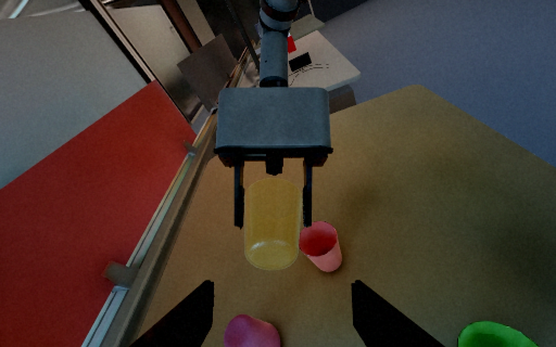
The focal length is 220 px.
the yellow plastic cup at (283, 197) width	0.059 m.
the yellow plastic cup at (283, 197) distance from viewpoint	0.249 m.
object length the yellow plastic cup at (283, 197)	0.100 m.
